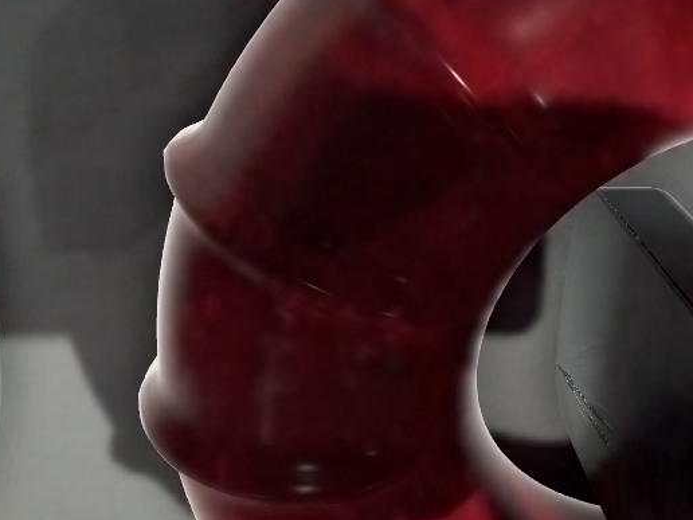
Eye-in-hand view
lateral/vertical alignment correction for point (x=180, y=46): Approximately 0.9 centimeters left and 1.9 centimeters up.
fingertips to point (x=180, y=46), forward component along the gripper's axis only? About 0.8 centimeters, forward only.
